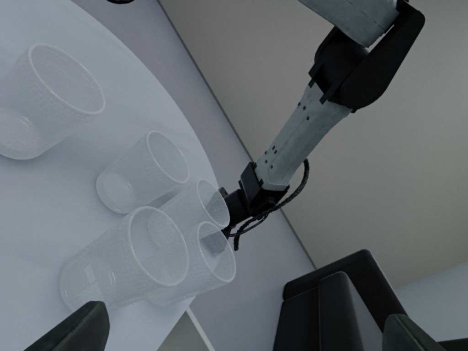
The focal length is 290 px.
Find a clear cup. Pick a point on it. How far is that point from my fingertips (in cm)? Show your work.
Where the fingertips would meet: at (243, 319), depth ≈ 9.4 cm
Clear cup: at (139, 267), depth ≈ 23.1 cm
Forward = object depth - fingertip depth = 23.1 - 9.4 = 13.7 cm
Right of the fingertips ≈ -7.8 cm
Down from the fingertips ≈ 2.6 cm
Straight-line distance = sqrt(forward^2 + right^2 + down^2) = sqrt(13.7^2 + (-7.8)^2 + 2.6^2) = 16.0 cm
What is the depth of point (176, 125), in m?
0.71
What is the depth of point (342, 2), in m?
0.30
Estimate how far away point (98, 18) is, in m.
1.58
